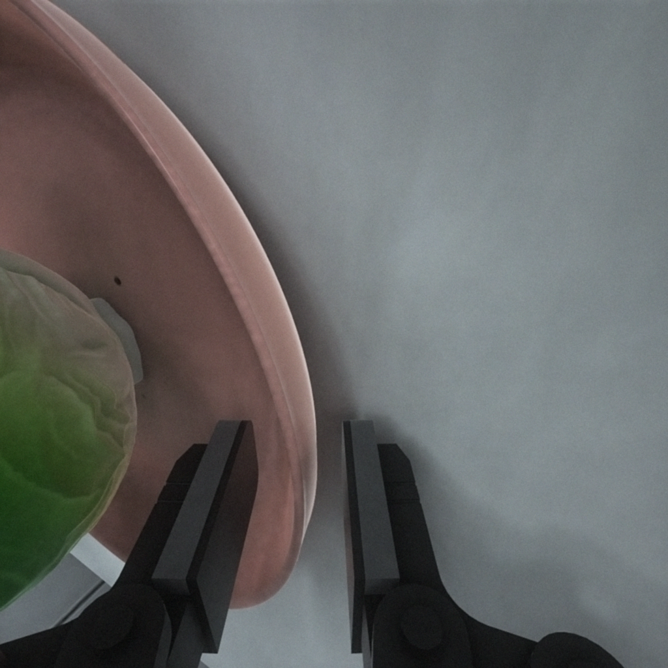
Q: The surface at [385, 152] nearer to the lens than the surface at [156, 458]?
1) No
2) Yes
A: 2)
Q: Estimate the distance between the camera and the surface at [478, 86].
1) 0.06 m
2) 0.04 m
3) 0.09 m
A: 1)
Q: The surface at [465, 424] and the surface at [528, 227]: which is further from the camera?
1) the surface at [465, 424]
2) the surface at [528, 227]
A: 1)
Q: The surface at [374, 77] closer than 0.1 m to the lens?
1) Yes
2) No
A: 1)
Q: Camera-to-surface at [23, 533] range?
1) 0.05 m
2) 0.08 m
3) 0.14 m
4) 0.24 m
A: 2)
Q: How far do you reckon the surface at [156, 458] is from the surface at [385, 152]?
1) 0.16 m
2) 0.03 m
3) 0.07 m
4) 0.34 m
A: 1)
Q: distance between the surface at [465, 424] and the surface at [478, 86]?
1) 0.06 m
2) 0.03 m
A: 1)
